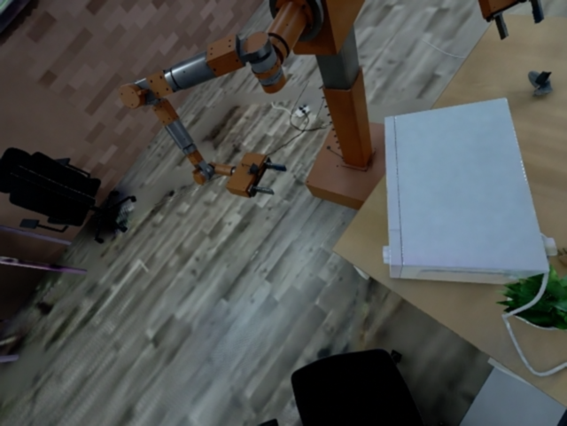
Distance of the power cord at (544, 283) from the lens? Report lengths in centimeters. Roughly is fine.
53 centimetres.

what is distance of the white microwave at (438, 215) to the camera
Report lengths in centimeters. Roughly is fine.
63 centimetres.

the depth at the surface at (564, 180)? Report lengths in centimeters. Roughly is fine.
77 centimetres.

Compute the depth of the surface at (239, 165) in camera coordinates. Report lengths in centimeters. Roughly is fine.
88 centimetres.

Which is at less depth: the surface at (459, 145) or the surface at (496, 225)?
The surface at (496, 225).

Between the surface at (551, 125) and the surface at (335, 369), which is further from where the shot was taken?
The surface at (335, 369).

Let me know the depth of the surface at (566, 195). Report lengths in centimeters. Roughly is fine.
76 centimetres.

